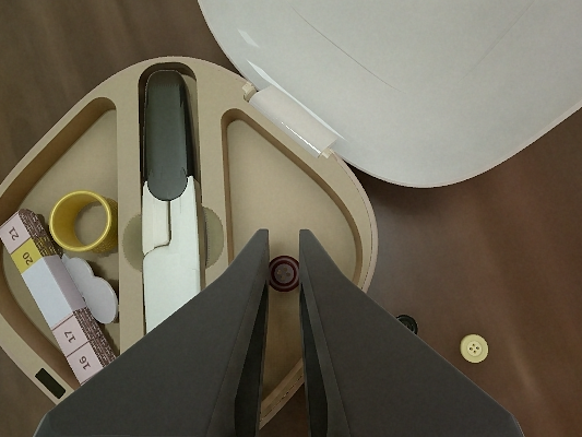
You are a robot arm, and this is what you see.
Would you say the folded tape measure located at [16, 231] is behind the cream button located at [476, 356], depth-wise, from the camera's view?
no

Would you say the white scalloped disc located at [102, 310] is behind the point at [448, 364], depth-wise, from the camera's view?
yes

Would you say the point at [347, 120] is behind the point at [383, 189], depth-wise, from the camera's view?
no

Would you say the point at [27, 32] is behind the yellow ring thimble located at [66, 234], depth-wise, from the camera's view?
yes

Would you say the dark red button located at [292, 283] is behind the point at [400, 219], depth-wise, from the camera's view?
no

I want to know how far the point at [233, 142] is from the camera.
Its depth is about 5.4 in.

What's the range from the camera to the point at [366, 51]?
Maybe 4.9 in.

